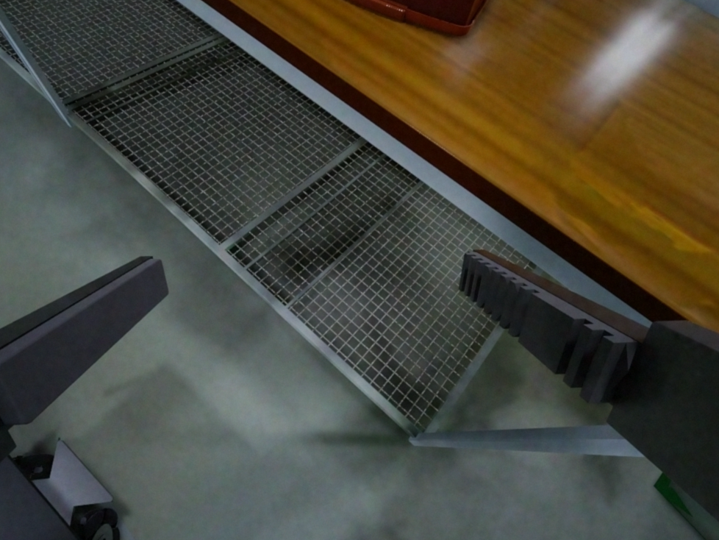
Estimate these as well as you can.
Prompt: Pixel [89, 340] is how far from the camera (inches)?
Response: 2 in.

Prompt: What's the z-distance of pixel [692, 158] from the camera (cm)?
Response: 35 cm.

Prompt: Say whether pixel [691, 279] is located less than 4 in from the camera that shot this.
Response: No.

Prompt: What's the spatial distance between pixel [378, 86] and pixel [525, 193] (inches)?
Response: 6 in.

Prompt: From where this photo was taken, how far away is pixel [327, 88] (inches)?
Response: 13 in.

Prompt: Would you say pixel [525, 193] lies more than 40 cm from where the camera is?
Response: No.

